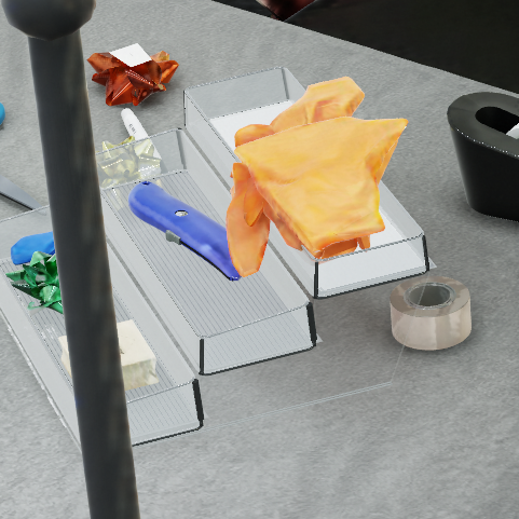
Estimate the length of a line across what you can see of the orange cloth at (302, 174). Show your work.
Real span ≈ 10.8 cm
Edges: (229, 191), (391, 154)
Span in pixels = √((391 - 229)² + (191 - 154)²) = 166 px
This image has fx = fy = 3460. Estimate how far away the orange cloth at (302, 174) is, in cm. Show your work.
Distance = focal length × real span / span in pixels = 3460 × 10.8 / 166 = 225.1 cm
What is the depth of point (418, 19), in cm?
316.5
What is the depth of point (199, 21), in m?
2.623
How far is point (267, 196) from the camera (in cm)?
214.3
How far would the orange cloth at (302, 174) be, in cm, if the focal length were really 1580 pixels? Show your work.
Distance = focal length × real span / span in pixels = 1580 × 10.8 / 166 = 102.8 cm
